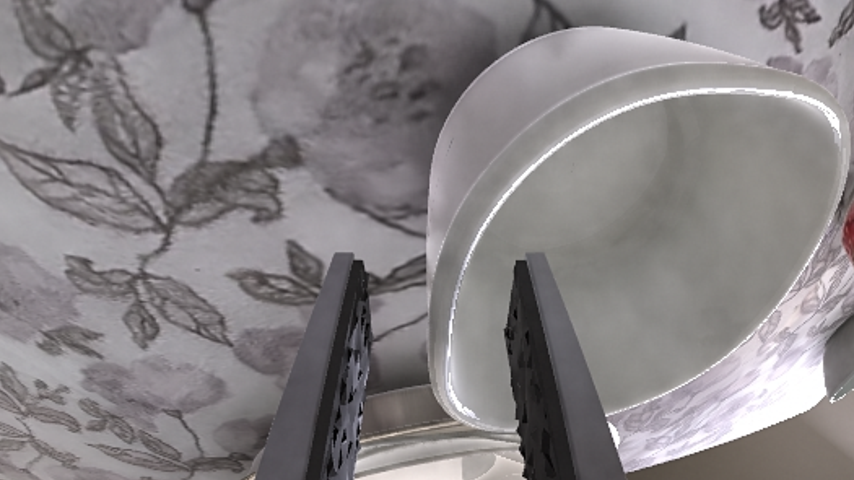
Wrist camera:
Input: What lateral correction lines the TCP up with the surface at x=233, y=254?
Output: Left: 6.6 centimetres
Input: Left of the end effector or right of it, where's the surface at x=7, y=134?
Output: Left
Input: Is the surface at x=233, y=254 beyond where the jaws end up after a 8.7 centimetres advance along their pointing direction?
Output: No
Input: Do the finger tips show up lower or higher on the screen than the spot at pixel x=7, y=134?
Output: Lower
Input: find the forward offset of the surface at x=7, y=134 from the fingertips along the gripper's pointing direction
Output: Roughly 2.0 centimetres
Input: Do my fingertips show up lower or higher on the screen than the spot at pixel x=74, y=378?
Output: Higher
